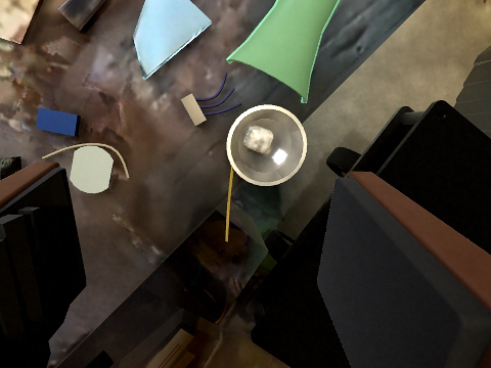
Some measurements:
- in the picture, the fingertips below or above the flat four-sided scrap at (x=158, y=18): below
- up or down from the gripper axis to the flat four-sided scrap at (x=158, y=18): up
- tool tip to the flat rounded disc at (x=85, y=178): 115 mm
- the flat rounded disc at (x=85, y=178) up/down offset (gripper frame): down: 25 mm
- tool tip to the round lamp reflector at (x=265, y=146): 96 mm
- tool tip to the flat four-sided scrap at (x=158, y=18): 122 mm
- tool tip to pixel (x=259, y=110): 96 mm
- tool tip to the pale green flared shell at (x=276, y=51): 105 mm
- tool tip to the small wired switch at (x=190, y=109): 99 mm
